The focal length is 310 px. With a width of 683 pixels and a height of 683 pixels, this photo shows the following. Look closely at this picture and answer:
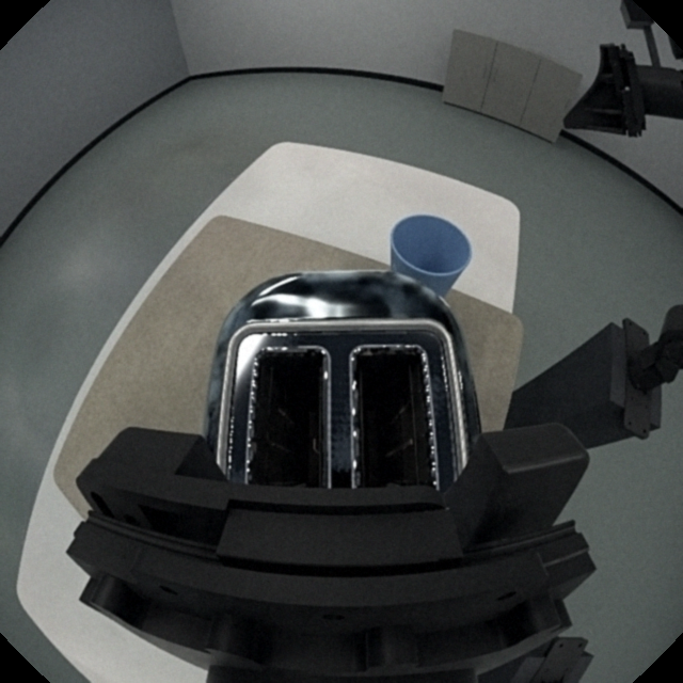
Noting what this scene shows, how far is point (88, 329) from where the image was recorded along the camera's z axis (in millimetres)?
1294

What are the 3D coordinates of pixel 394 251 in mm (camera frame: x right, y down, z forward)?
(48, -82, 272)

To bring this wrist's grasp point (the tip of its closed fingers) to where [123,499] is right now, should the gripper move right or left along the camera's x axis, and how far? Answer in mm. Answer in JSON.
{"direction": "left", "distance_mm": 37}

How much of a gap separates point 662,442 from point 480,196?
5.623ft

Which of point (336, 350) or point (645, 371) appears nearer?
point (336, 350)

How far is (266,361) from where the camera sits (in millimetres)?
179

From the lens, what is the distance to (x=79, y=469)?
0.28 meters

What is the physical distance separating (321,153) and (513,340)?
562 mm

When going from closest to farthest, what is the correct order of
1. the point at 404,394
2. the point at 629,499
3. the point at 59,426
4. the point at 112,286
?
1. the point at 404,394
2. the point at 629,499
3. the point at 59,426
4. the point at 112,286

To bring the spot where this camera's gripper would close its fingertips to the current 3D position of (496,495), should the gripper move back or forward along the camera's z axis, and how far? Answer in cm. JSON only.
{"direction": "back", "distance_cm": 10.6}

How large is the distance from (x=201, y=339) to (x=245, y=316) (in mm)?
226

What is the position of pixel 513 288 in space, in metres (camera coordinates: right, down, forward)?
(0.279, -0.086, 0.442)

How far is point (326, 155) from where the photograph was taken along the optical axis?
0.60m

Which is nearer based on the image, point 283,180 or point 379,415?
point 379,415

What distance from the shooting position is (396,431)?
0.25 metres

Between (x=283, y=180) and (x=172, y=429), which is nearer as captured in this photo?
(x=172, y=429)

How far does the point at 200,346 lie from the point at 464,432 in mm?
324

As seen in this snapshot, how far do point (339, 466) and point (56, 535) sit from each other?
0.54 m

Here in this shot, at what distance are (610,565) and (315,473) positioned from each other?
1604mm

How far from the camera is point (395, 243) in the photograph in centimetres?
30.3

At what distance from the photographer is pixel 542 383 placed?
55.9 centimetres

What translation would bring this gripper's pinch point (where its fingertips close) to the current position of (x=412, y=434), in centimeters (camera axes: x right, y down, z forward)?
(4.2, -1.8, 3.9)

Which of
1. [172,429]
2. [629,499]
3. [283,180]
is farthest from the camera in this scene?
[629,499]

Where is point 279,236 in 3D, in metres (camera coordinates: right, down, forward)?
(-0.092, -0.155, 0.432)

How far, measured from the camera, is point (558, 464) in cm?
3.9

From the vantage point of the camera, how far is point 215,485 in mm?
37

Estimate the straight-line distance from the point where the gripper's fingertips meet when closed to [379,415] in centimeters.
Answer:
14.7
